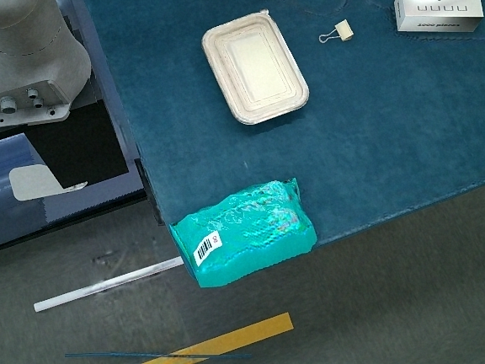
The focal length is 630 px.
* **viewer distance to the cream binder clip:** 1.08 m
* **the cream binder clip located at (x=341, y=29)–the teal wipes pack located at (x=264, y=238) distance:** 0.40 m
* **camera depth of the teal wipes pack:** 0.92 m
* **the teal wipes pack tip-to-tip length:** 0.19 m
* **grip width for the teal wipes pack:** 0.12 m
